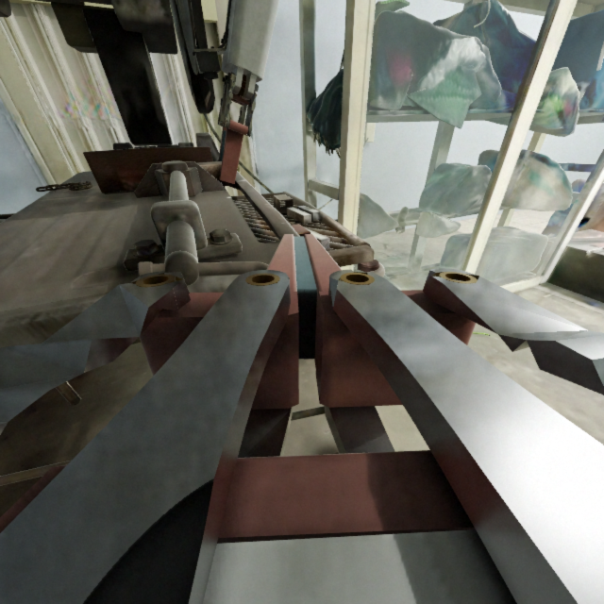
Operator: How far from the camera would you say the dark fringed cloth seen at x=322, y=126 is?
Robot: It's 65.4 centimetres away.
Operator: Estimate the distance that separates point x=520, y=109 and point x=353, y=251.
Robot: Roughly 88.3 centimetres in a straight line.
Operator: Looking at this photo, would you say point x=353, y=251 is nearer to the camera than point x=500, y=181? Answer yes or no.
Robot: Yes
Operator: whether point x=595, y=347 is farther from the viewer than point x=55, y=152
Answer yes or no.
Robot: No
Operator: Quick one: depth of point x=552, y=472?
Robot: Somewhere near 1.4 centimetres.
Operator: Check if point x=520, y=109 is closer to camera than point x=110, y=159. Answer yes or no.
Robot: No
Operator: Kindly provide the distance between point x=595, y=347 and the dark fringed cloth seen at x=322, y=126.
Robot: approx 79.1 centimetres
